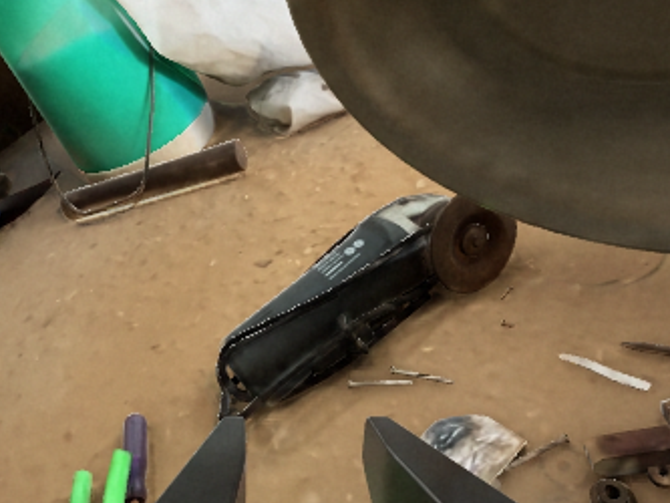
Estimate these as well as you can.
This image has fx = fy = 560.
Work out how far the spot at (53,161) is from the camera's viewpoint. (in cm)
119.7 cm
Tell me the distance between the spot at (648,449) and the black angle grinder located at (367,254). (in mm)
243 mm
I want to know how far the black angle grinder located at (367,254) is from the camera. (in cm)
53.6 cm
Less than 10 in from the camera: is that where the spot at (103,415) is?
No
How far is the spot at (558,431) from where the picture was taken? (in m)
0.448 m
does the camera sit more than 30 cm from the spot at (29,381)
Yes
